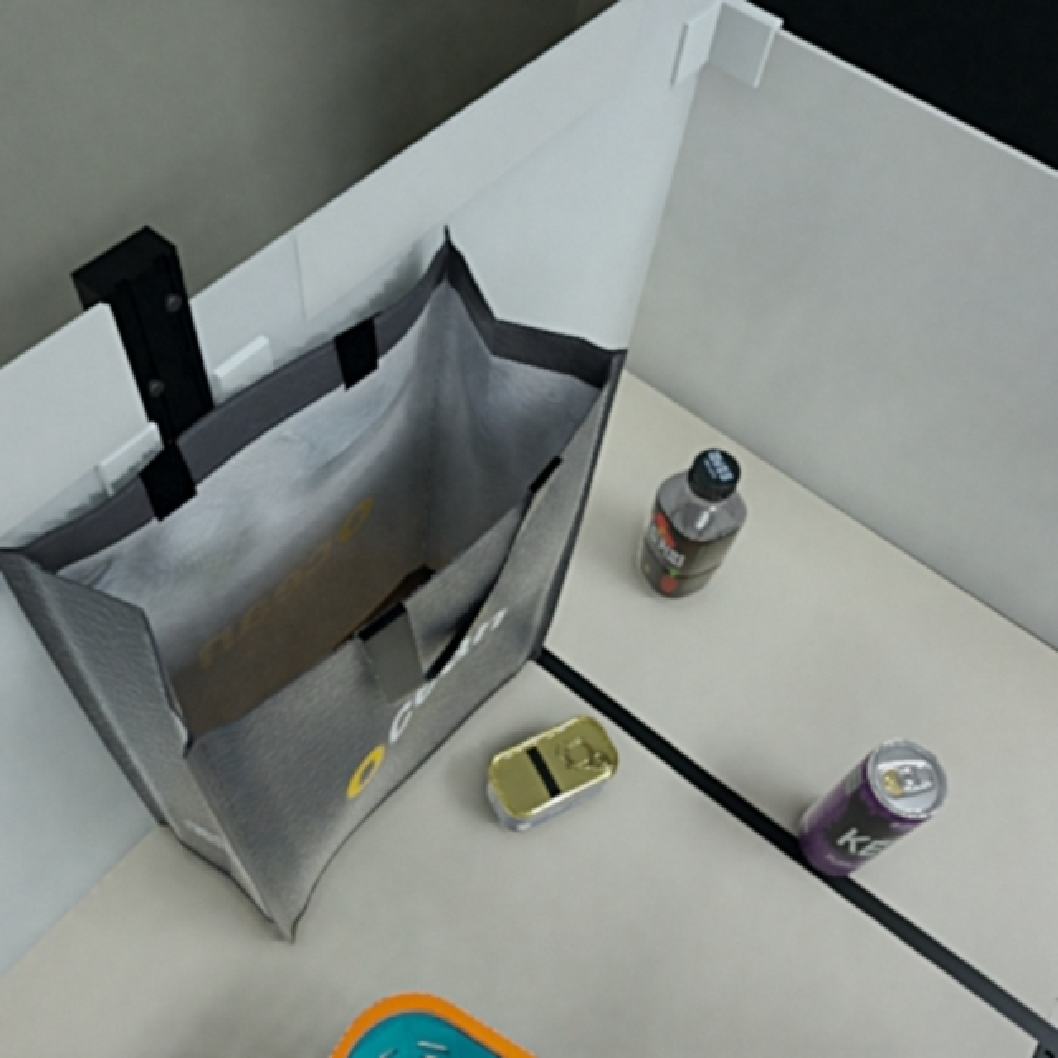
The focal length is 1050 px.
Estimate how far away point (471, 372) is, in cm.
62.6
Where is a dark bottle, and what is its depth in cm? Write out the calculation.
Position in the image: (690, 521)
Edges: (646, 519), (727, 556)
Span in the image = √((727 - 646)² + (556 - 519)²) = 89 px
Real span ≈ 7.4 cm
Depth = focal length × real span / span in the image = 1050 × 7.4 / 89 = 87.3 cm
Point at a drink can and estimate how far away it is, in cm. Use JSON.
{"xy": [868, 792], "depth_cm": 70.3}
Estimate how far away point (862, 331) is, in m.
0.85
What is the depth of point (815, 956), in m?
0.78
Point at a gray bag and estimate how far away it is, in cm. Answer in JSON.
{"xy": [364, 595], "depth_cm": 85.0}
